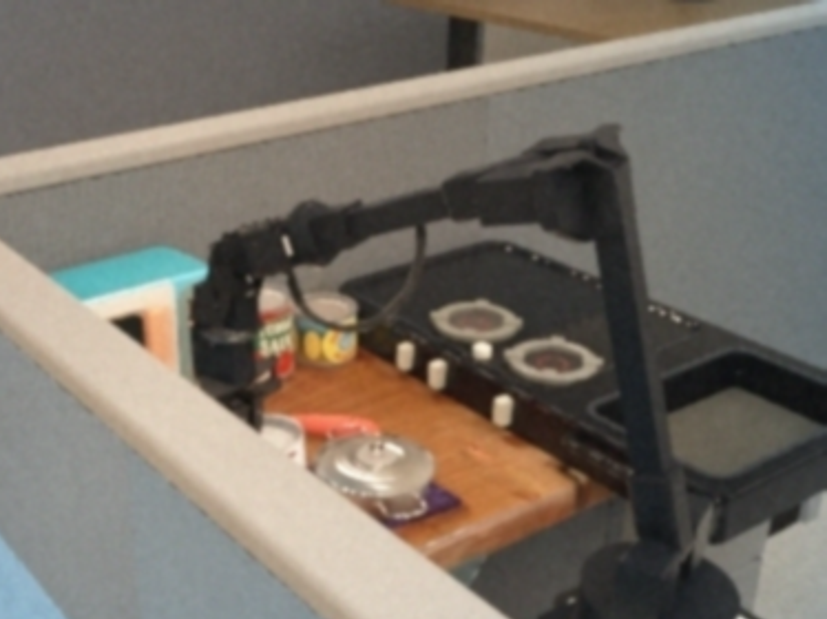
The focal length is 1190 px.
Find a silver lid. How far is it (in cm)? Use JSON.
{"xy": [399, 460], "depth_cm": 100.0}
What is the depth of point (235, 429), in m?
0.706
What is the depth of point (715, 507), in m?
0.943
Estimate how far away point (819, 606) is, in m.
2.030
